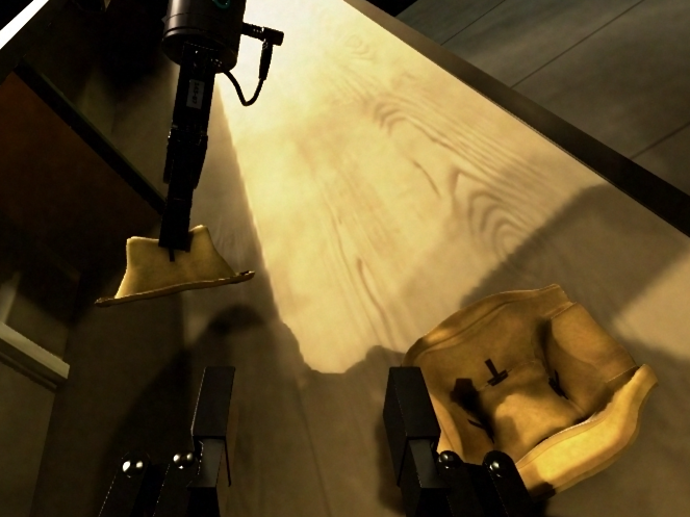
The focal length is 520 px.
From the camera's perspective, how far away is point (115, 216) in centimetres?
74.3

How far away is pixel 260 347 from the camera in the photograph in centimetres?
46.5

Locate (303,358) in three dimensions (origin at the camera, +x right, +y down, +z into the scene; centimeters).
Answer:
(-3.6, 8.4, 43.1)

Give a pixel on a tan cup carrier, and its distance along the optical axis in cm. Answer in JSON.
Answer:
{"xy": [204, 269], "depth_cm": 33.6}

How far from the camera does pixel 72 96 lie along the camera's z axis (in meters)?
1.14

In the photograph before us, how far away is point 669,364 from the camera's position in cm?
30.0

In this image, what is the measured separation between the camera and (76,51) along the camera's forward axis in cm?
133.5

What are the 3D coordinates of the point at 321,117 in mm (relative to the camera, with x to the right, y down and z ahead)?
(-35, -189, 702)

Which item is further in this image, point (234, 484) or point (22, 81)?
point (22, 81)

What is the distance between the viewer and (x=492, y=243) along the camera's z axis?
0.41m

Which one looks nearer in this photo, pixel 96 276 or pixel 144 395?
pixel 144 395

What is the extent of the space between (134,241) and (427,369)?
0.20 meters

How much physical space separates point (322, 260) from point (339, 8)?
0.62 metres

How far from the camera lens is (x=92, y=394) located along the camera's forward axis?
549 mm

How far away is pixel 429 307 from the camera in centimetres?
40.4

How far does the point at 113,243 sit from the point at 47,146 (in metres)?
0.17

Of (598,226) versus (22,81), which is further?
(22,81)

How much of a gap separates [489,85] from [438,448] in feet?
1.32
